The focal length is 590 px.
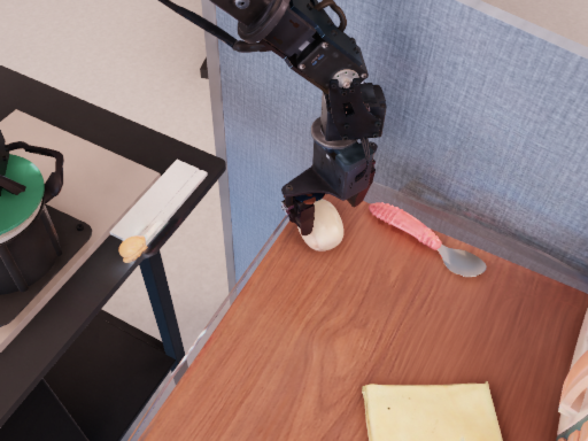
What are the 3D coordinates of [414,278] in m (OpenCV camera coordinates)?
(0.116, 0.056, 0.566)

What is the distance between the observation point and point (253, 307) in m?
0.540

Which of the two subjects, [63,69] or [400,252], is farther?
[63,69]

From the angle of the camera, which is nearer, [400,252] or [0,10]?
[400,252]

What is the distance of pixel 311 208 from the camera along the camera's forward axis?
20.20 inches

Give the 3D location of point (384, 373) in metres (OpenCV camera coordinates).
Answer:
(0.077, 0.132, 0.504)

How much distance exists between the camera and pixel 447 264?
573 mm

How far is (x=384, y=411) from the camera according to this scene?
0.473 m

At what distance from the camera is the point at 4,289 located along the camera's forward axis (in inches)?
19.66

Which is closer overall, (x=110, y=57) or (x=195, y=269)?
(x=195, y=269)

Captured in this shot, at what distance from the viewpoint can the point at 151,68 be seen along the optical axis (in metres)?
1.882

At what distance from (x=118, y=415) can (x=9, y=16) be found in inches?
63.09

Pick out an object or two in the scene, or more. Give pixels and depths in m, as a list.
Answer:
- red handled utensil (393, 216): 0.592 m

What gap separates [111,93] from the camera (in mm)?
1799

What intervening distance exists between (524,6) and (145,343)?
1882 mm

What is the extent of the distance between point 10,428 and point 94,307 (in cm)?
32.1

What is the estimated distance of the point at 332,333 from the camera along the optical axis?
1.726 feet

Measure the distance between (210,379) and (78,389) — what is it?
0.648 meters
